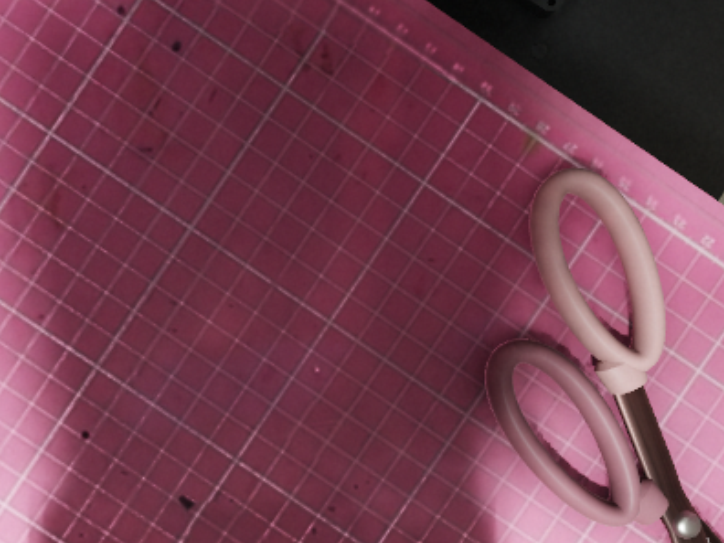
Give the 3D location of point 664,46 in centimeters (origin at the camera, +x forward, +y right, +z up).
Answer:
(54.9, 23.8, 17.7)

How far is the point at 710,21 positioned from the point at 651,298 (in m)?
0.47

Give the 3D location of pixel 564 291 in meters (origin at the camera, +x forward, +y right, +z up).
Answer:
(0.179, 0.055, -0.007)

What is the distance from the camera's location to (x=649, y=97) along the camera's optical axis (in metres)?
0.54

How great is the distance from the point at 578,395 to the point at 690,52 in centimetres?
47.2

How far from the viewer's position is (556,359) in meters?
0.18

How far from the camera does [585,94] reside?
1.758 ft

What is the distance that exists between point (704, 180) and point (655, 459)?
0.43 metres

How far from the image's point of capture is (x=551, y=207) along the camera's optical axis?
0.18 m

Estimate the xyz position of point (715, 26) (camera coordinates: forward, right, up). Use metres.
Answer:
(0.556, 0.279, 0.192)

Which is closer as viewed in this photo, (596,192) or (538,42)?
(596,192)

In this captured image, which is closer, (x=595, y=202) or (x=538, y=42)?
(x=595, y=202)

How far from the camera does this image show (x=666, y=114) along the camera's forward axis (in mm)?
544

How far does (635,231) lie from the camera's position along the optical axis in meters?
0.18

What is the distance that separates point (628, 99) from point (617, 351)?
419 millimetres

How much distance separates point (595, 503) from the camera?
0.572 feet

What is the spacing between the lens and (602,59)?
0.54 metres

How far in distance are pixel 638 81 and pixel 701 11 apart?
0.244 feet

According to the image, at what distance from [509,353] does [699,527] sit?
0.07 m

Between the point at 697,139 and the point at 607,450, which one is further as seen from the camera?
the point at 697,139

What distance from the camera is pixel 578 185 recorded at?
182mm
